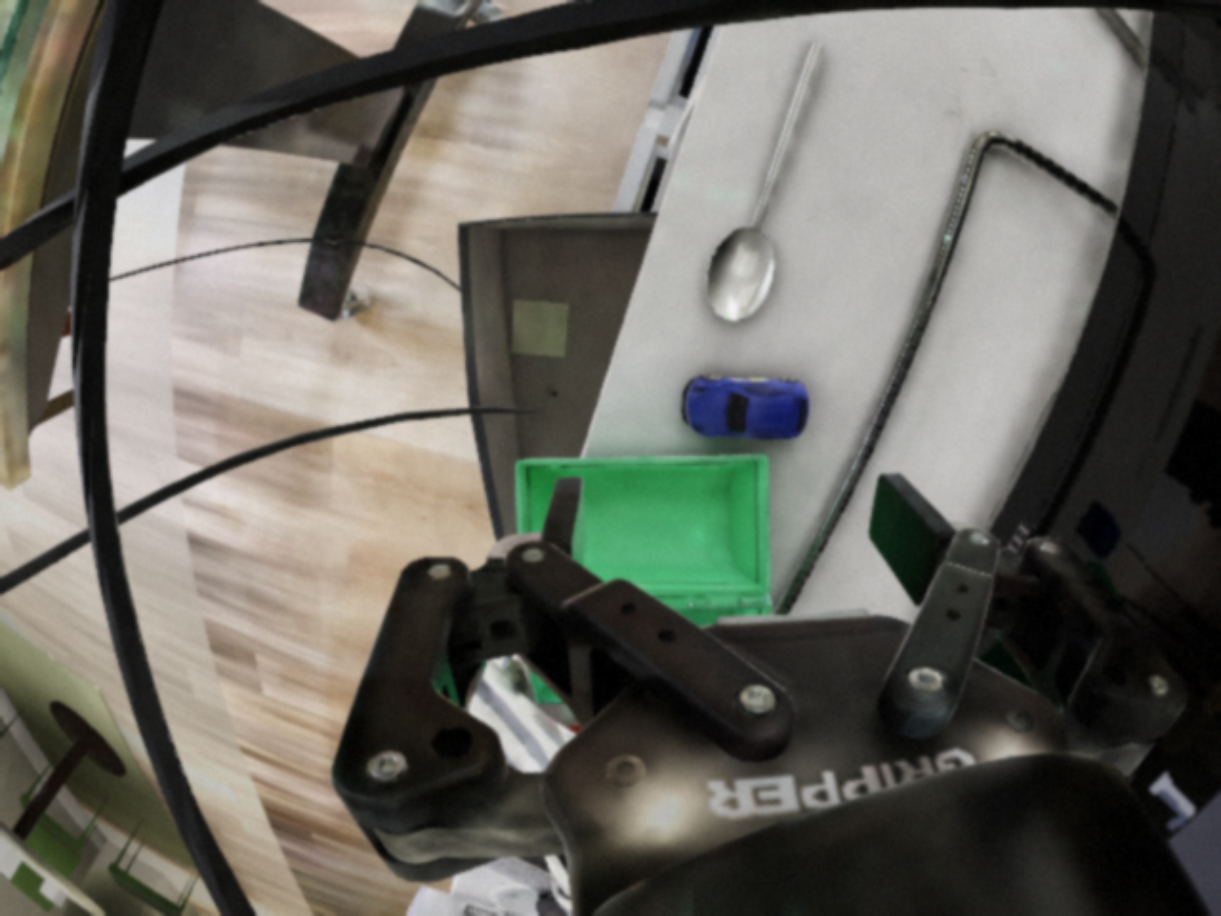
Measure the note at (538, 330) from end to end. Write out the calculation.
Real size ≈ 4.9 cm
Edge pixels: (537, 354), (541, 301)
Size in pixels = √((541 − 537)² + (354 − 301)²) = 53 px
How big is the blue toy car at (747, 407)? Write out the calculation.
Real size ≈ 7.1 cm
Edge pixels: (681, 404), (808, 410)
Size in pixels = √((808 − 681)² + (410 − 404)²) = 127 px
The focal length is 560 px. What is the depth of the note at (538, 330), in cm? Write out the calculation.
Depth = focal length × real size / size in pixels = 560 × 4.9 / 53 = 51.8 cm
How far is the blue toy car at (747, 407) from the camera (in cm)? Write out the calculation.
Depth = focal length × real size / size in pixels = 560 × 7.1 / 127 = 31.3 cm
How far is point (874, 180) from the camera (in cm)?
25.8
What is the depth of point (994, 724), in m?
0.064
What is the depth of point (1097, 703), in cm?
6.2
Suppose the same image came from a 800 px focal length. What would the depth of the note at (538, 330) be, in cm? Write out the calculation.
Depth = focal length × real size / size in pixels = 800 × 4.9 / 53 = 74.0 cm
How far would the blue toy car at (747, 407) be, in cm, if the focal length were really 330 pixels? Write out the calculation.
Depth = focal length × real size / size in pixels = 330 × 7.1 / 127 = 18.4 cm
